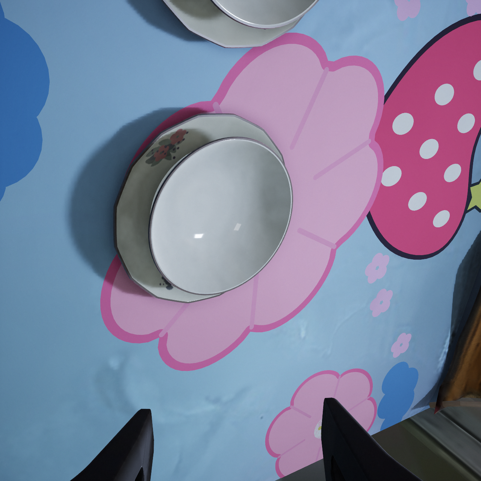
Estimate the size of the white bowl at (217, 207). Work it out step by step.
Physical size: about 9.0 cm
Edges: (161, 274), (278, 156)
Size in the image = sqrt((278 - 161)^2 + (274 - 156)^2) = 166 px
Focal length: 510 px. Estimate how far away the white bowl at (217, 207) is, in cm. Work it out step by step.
Distance from the camera = focal length * physical size / size in the image = 510 * 9.0 / 166 = 27.7 cm
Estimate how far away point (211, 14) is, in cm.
25.9
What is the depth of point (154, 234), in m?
0.270
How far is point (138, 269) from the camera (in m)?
0.286
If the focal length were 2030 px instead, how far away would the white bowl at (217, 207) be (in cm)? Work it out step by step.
Distance from the camera = focal length * physical size / size in the image = 2030 * 9.0 / 166 = 110.1 cm
